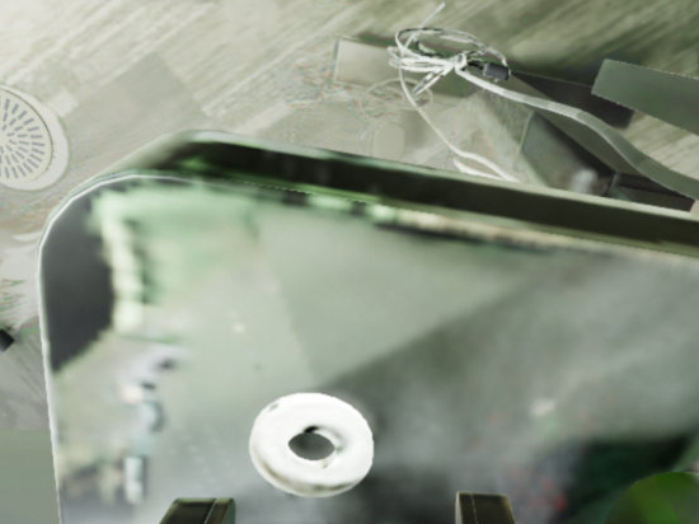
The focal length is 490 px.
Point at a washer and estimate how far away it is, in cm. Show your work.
Location: (348, 436)
Opposite edges: (249, 445), (372, 445)
Size in the image = 372 - 249 = 123 px
Real size ≈ 2.0 cm
Distance from the camera = focal length · real size / size in the image = 490 · 2.0 / 123 = 8.0 cm
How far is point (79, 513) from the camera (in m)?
0.089
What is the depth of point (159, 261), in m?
0.069
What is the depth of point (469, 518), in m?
0.063
